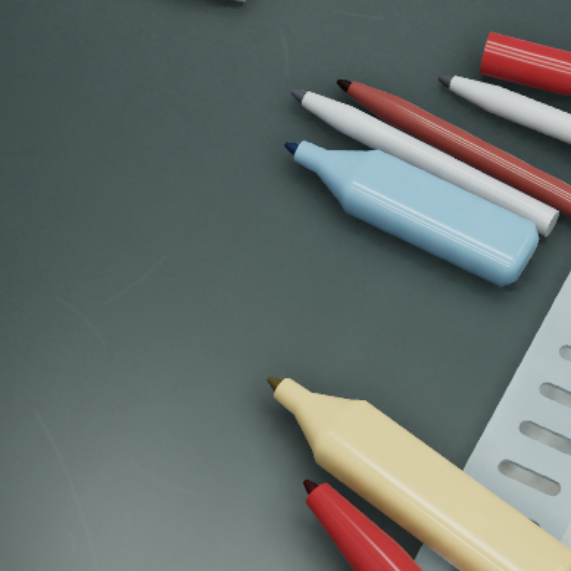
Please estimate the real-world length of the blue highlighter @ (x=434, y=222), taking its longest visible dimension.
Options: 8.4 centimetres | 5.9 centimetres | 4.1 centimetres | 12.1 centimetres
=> 8.4 centimetres
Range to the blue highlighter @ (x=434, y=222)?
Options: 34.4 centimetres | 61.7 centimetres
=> 61.7 centimetres
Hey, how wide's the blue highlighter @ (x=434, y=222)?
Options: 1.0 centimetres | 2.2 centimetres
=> 2.2 centimetres
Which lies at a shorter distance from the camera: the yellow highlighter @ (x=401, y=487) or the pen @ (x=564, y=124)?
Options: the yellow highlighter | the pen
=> the yellow highlighter
